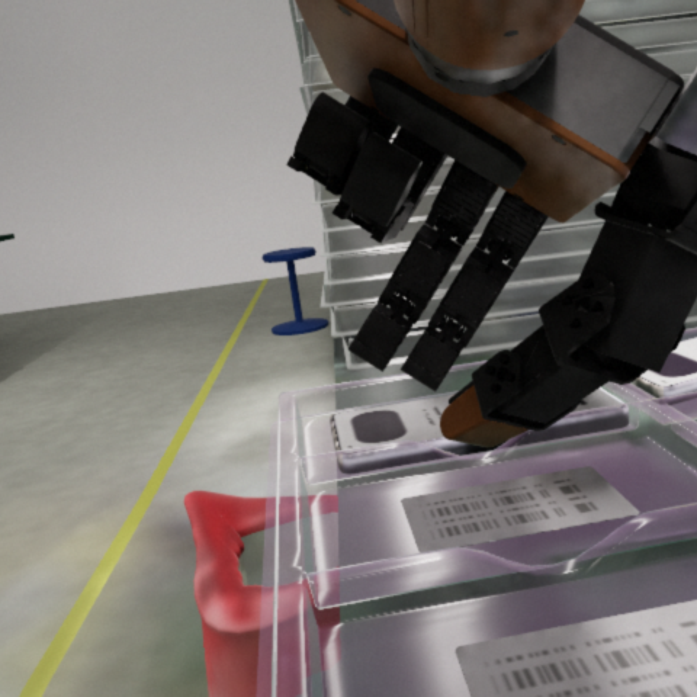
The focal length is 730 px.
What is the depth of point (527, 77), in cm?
21.6
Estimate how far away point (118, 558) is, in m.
1.83
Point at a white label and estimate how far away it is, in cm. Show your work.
Pixel: (524, 516)
Opposite edges: (409, 526), (616, 490)
Size in the image = sqrt((616 - 409)**2 + (526 - 490)**2) = 210 px
Actual size ~ 8.1 cm
Depth = focal length * actual size / size in the image = 730 * 8.1 / 210 = 28.2 cm
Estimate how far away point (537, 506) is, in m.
0.28
